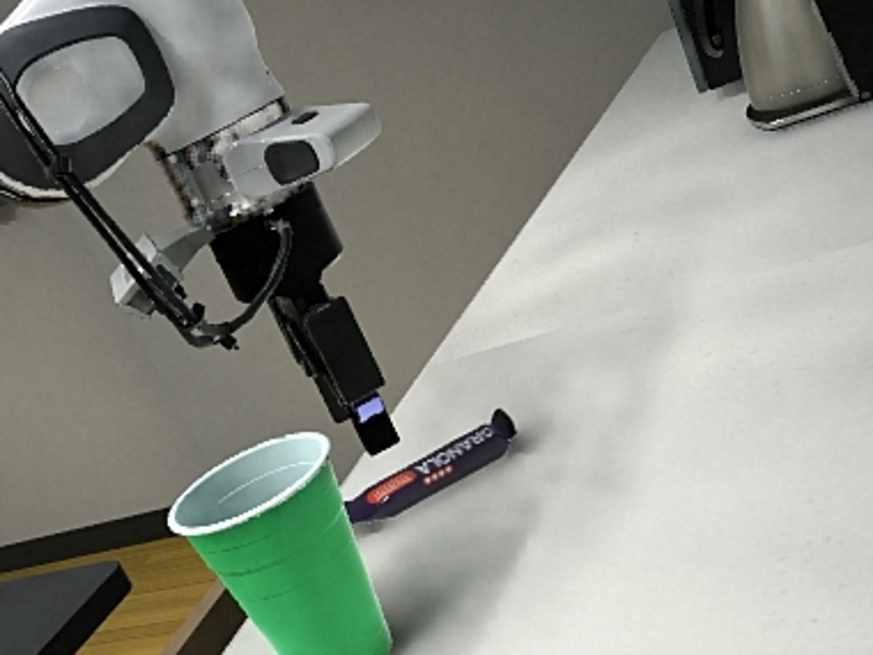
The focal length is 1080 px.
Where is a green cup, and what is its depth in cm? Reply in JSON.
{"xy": [272, 518], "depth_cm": 51.4}
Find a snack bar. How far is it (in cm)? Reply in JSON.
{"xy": [437, 476], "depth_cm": 71.6}
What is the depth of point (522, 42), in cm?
217.3
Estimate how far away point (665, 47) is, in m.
1.895
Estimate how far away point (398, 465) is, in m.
0.794
